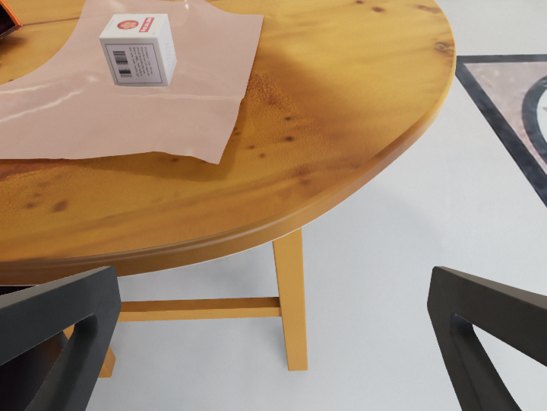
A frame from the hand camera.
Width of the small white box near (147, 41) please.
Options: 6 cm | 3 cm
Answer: 6 cm
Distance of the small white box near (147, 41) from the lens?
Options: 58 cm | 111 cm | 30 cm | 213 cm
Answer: 30 cm
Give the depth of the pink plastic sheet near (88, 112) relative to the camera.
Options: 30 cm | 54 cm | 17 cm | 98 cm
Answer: 30 cm
